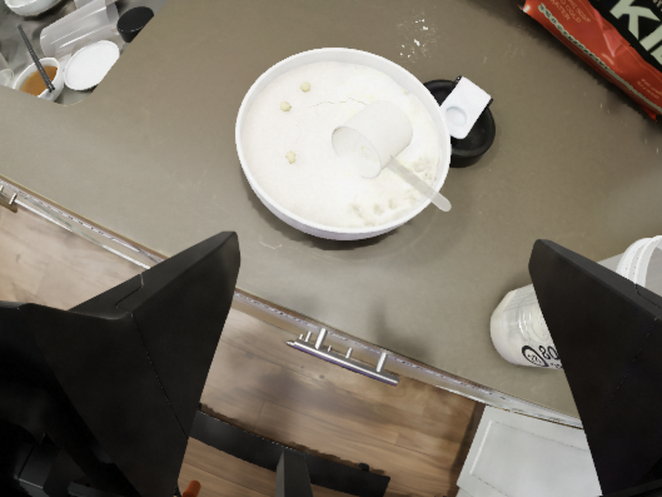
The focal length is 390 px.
* **the powder at (341, 75) distance from lens:** 31 centimeters
* **the white bowl at (401, 79) distance to camera:** 32 centimeters
* **deeper object, the white plastic scoop at (392, 137) vs point (645, 119):** point (645, 119)
* **point (202, 230) vs point (608, 379) nearer:** point (608, 379)
* **distance from camera to point (341, 24):** 40 centimeters
